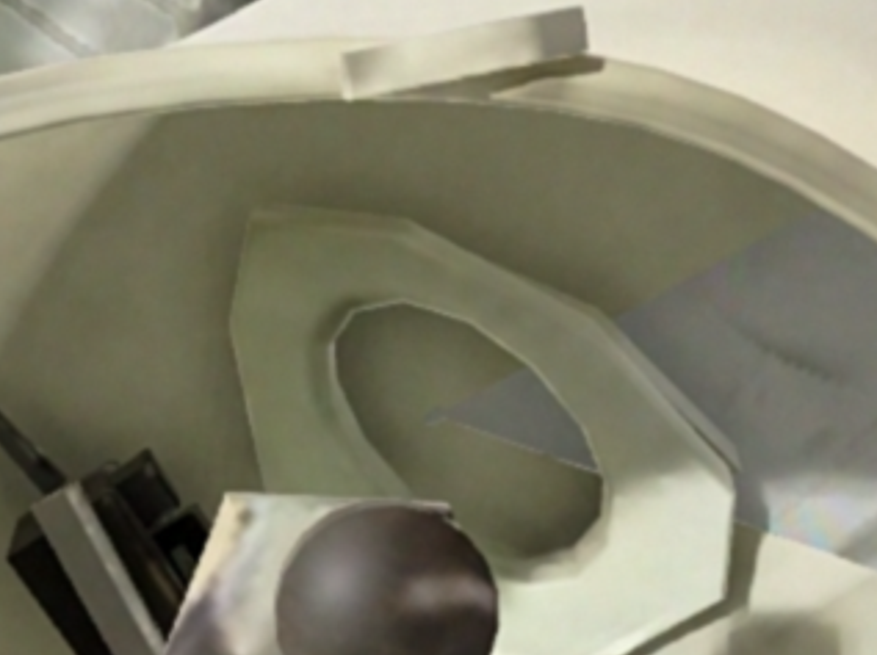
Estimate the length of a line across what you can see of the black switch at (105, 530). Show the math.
Actual size ~ 2.7 cm
Edge pixels: (27, 587), (171, 483)
Size in the image = sqrt((171 - 27)**2 + (587 - 483)**2) = 178 px
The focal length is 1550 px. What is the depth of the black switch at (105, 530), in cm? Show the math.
Depth = focal length * actual size / size in the image = 1550 * 2.7 / 178 = 23.5 cm
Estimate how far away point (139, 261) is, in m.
0.250
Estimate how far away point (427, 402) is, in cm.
26.0
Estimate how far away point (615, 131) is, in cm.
25.1
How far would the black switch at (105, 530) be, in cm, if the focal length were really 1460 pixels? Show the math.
Depth = focal length * actual size / size in the image = 1460 * 2.7 / 178 = 22.1 cm
